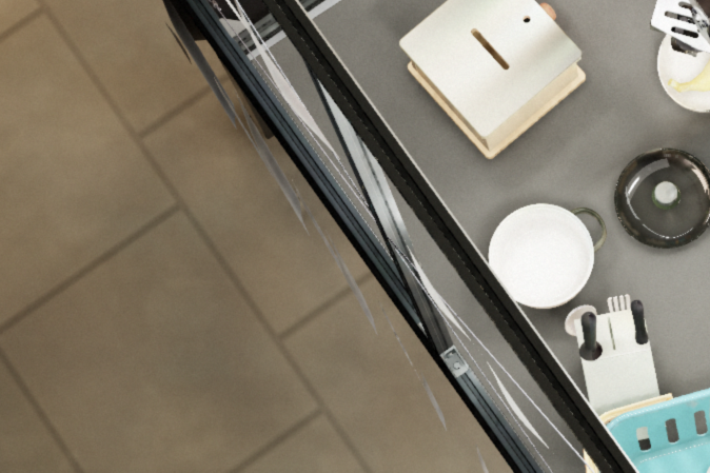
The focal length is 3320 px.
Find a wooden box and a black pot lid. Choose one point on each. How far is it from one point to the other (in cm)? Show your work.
Wooden box: at (501, 61), depth: about 376.5 cm
Black pot lid: at (657, 199), depth: about 369.5 cm
Difference in the image plane: about 23.2 cm
Depth difference = 376.5 - 369.5 = 7.0 cm
Distance = sqrt(difference in the image plane^2 + depth difference^2) = sqrt(23.2^2 + 7.0^2) = 24.2 cm
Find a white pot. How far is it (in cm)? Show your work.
Pixel: (530, 253)
Opposite edges: (488, 251), (593, 260)
Span in pixels = sqrt((593 - 488)^2 + (260 - 251)^2) = 105 px
Physical span: about 11.7 cm
Distance = focal length * physical span / span in pixels = 3320 * 11.7 / 105 = 369.9 cm
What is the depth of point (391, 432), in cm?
442.6
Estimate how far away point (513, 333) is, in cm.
238.4
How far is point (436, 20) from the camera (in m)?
3.683
